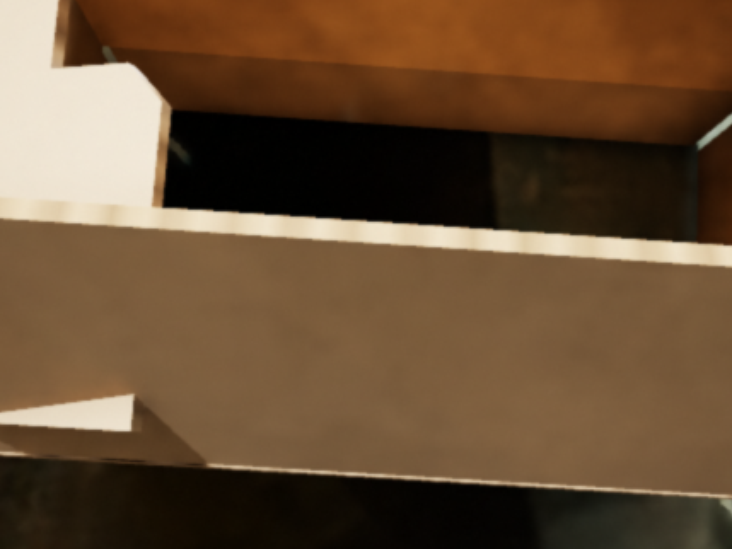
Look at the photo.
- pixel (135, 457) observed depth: 17.9 centimetres
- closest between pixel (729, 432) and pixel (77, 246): pixel (77, 246)
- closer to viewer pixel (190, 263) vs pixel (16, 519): pixel (190, 263)
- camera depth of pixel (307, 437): 16.8 centimetres
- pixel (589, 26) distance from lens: 34.3 centimetres
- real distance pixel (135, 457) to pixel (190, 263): 6.4 centimetres
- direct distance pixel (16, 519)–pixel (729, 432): 34.5 centimetres
